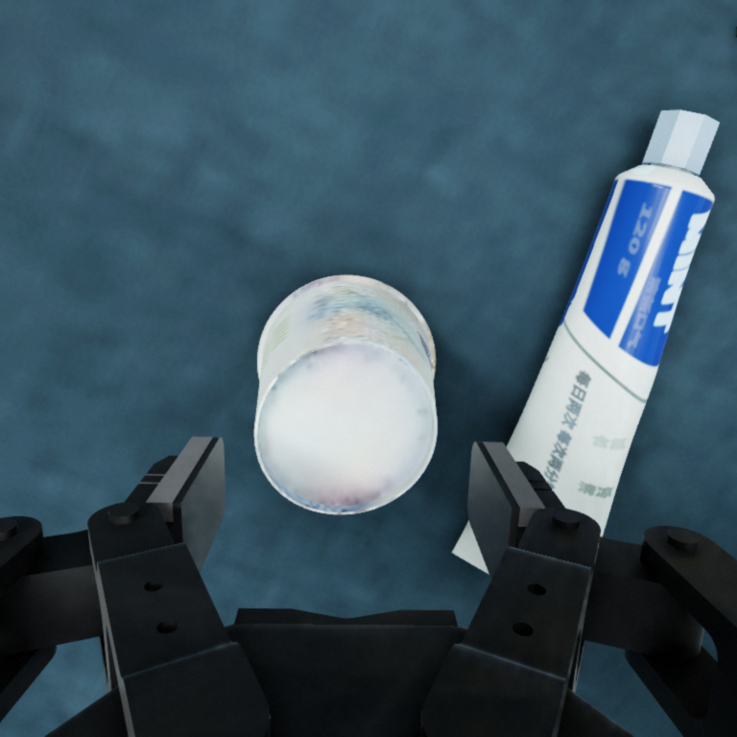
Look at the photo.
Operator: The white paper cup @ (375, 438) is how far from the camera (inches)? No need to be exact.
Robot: 7 inches
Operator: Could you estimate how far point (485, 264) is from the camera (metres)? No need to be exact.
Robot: 0.25 metres
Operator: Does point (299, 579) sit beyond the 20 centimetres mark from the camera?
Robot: Yes
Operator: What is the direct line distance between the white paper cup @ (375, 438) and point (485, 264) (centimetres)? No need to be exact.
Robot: 10 centimetres
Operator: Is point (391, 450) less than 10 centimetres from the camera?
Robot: No
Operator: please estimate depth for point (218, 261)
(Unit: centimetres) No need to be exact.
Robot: 25 centimetres
